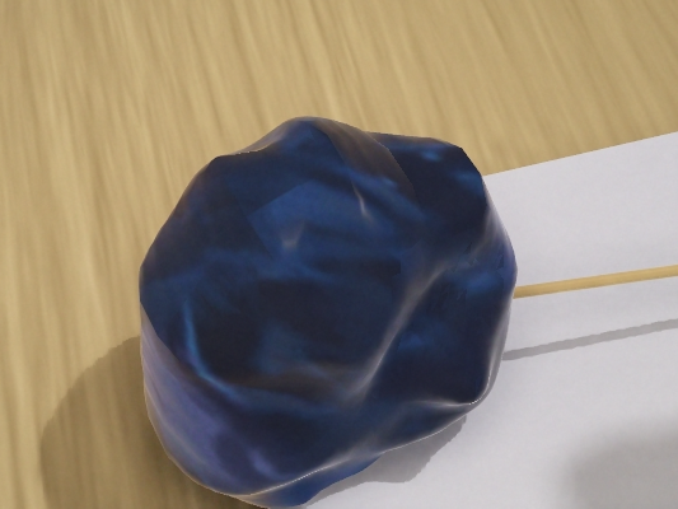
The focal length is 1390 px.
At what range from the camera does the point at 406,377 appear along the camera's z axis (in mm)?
281

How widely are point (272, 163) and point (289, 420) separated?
0.052 meters

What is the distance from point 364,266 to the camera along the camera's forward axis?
0.840ft

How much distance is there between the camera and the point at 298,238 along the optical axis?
255 millimetres

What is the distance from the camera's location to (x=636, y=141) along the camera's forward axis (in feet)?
1.167

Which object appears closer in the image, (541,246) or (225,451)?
(225,451)

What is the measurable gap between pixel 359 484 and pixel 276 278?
0.223ft

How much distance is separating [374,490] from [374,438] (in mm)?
18

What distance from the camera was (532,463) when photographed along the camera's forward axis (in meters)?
0.301

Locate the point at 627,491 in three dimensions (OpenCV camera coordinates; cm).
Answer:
(6.1, 5.0, 29.5)

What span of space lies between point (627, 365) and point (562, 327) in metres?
0.017

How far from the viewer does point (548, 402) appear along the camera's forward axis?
0.310 meters

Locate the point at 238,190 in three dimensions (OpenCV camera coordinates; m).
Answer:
(-0.019, -0.012, 0.261)

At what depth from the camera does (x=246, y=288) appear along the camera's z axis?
25.6 cm

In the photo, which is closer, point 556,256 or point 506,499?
point 506,499

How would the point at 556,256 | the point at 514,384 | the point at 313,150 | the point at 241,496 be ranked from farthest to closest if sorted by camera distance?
the point at 556,256
the point at 514,384
the point at 241,496
the point at 313,150

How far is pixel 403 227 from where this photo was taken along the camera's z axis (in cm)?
26.1

